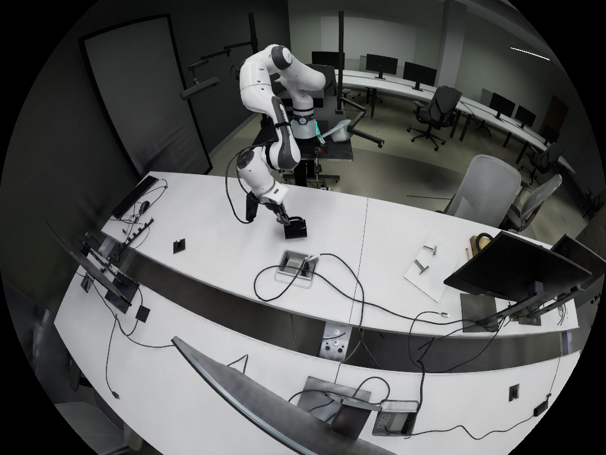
Prompt: I'm wondering how far the white rectangular board located at [432, 265] is from the screen located at [123, 289]. [mm] Digits only.
Response: 1527

Prompt: Distance from camera: which is greater, the keyboard located at [130, 196] or the screen located at [123, 289]?
Response: keyboard

Prompt: Based on this photo, what's the distance between the grey curved shell located at [338, 131] and the point at [471, 384]? [mm] Digits only.
Response: 1414

